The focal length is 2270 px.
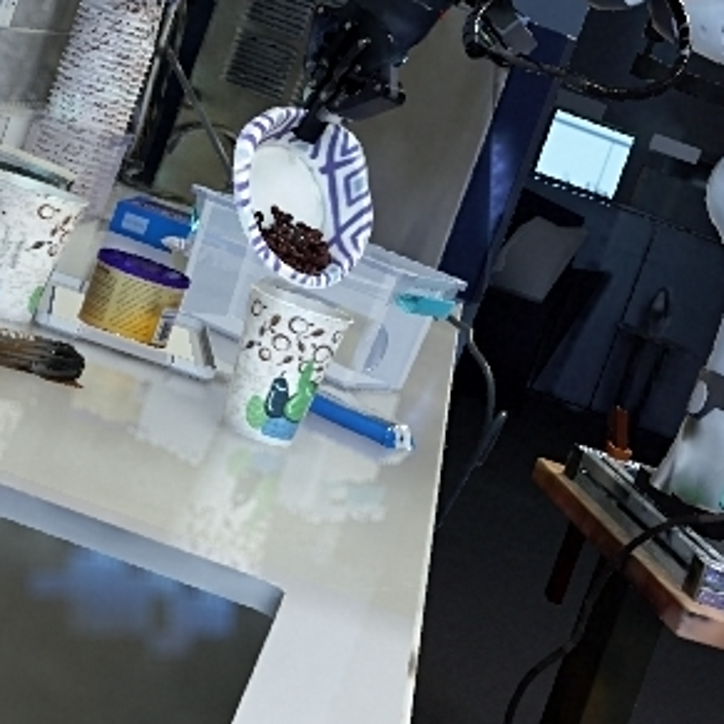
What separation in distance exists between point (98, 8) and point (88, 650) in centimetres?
149.5

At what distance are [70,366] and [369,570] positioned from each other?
36.8 cm

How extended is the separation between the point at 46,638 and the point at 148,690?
70 millimetres

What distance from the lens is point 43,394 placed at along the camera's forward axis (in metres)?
1.70

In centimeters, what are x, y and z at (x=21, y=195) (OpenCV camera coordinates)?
(-28.8, -14.1, 192.9)

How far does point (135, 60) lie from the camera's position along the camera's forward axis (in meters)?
2.88

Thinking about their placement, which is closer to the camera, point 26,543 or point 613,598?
point 26,543

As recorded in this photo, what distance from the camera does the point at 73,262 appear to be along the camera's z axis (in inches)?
96.43

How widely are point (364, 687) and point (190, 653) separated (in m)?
0.20

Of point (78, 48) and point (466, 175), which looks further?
point (466, 175)

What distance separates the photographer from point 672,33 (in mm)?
2185

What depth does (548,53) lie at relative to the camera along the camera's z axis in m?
3.45

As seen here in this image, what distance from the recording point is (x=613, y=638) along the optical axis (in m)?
2.43

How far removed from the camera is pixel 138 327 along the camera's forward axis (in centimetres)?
202.6

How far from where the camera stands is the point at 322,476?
69.88 inches

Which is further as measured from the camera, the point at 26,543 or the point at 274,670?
the point at 26,543

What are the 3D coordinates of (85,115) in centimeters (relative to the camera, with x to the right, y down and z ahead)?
(-33.7, -30.1, 278.0)
